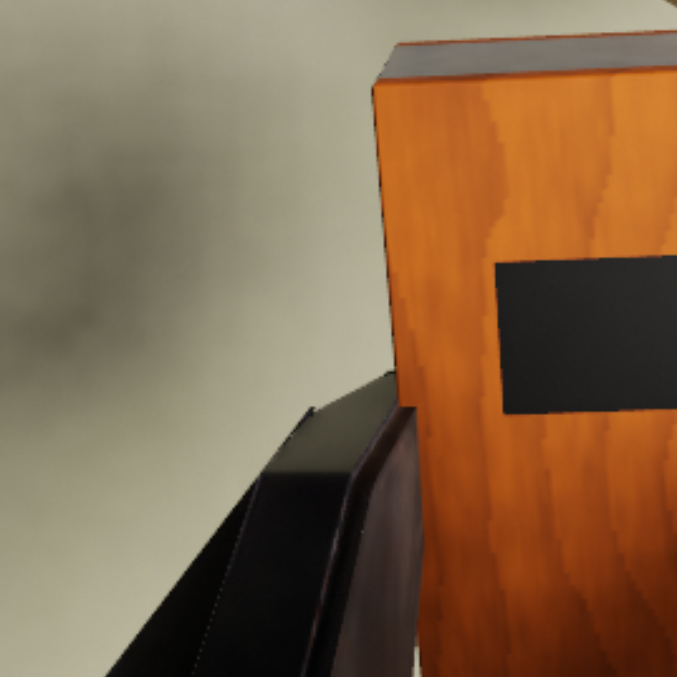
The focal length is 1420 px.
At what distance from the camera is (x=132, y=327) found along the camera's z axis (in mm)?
285

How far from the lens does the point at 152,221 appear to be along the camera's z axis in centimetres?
27.5

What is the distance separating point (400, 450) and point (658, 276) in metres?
0.024

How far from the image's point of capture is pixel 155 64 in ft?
0.851

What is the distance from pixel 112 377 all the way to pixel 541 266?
19.1cm

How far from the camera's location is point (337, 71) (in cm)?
27.4

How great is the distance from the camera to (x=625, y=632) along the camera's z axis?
0.394 ft

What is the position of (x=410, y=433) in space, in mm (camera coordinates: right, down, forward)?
(6, 7, 112)

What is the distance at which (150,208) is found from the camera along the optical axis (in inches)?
10.78

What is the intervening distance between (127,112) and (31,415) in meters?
0.064

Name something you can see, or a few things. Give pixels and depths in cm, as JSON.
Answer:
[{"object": "orange book", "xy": [668, 294], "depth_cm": 10.8}]

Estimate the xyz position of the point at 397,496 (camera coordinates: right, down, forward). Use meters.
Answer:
(0.004, 0.011, 0.106)

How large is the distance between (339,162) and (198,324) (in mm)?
43

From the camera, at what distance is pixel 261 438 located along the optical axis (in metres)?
0.311

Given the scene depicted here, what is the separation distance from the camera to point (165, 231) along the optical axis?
0.910 feet
